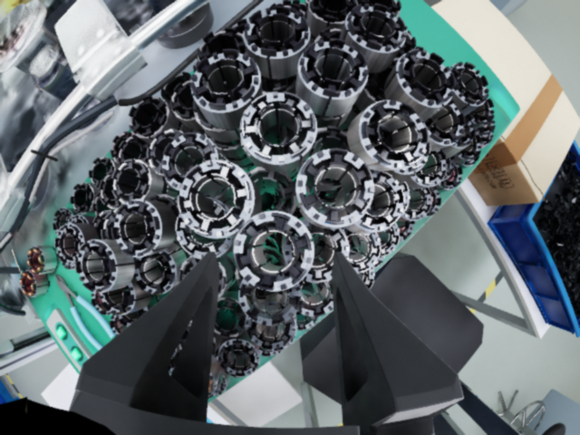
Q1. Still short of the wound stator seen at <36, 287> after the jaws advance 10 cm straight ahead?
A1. nope

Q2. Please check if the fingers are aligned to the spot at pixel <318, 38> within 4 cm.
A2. nope

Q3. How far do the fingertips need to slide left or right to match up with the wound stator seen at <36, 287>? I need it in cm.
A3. 32.4 to the left

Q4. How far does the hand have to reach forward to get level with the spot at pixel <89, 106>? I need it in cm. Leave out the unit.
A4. 21.3

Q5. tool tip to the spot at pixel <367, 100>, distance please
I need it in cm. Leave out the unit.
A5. 12.1

